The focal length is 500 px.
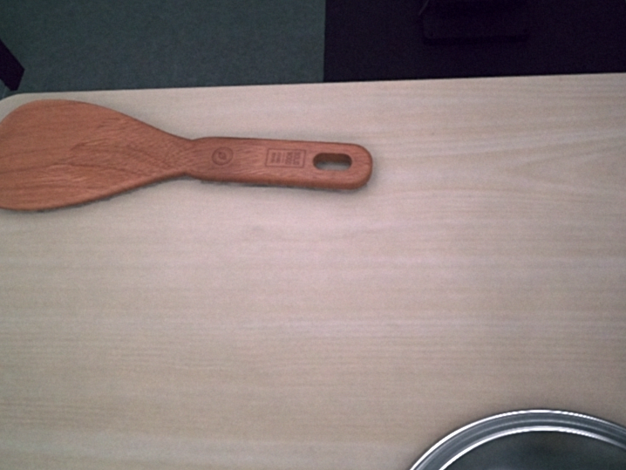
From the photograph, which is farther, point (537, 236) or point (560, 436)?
point (537, 236)

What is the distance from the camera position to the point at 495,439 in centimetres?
19.9

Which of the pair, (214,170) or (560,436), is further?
(214,170)

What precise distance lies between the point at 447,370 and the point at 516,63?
0.724m

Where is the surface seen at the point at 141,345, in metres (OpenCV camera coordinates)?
(-0.079, 0.051, 0.232)

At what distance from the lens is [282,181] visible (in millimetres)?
255

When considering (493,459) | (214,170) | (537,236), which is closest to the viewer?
(493,459)

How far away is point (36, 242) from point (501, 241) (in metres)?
0.234

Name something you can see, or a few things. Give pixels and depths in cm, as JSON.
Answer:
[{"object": "brown wooden spatula", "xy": [47, 133], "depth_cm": 28.5}]

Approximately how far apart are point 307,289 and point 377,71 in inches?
26.02

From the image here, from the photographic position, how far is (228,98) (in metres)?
0.292

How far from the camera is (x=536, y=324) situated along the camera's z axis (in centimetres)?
22.2

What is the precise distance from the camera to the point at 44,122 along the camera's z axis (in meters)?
0.289

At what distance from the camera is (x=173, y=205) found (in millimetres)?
263

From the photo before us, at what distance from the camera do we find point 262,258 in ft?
0.807

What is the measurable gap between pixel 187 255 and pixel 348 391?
10.2cm

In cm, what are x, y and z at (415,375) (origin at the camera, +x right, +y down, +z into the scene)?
(4.4, 6.0, 21.6)

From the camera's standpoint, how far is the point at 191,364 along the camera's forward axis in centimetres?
22.6
